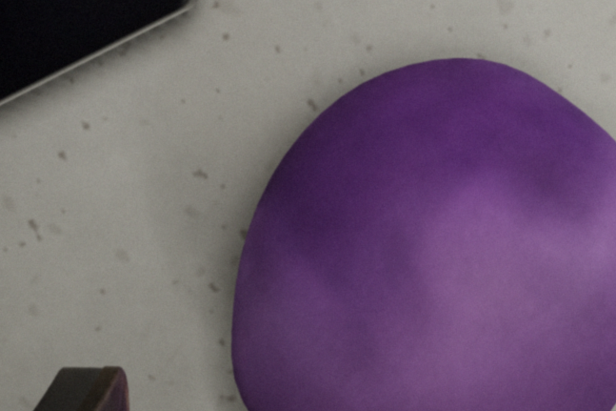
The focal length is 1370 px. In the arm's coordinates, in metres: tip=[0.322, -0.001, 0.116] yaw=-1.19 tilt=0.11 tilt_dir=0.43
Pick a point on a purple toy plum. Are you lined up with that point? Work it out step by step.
Purple toy plum: at (420, 279)
Where the gripper would land: (502, 271)
Offset right in the image: about -0.013 m
Offset up in the image: about -0.001 m
Image right, in the arm's axes = (cos(yaw), sin(yaw)) = (cos(-1.19), sin(-1.19)) = (0.372, -0.928)
Image up, in the arm's axes = (-sin(yaw), cos(yaw)) = (0.928, 0.372)
Move = offset right * image right + offset up * image up = -0.013 * (0.372, -0.928) + (-0.001) * (0.928, 0.372) = (-0.006, 0.012) m
Goal = tip + move = (0.322, -0.001) + (-0.006, 0.012) = (0.316, 0.011) m
Length of the move = sqrt((-0.006)^2 + 0.012^2) = 0.013 m
Lined up (within 0.02 m)? 0.013 < 0.02, so yes
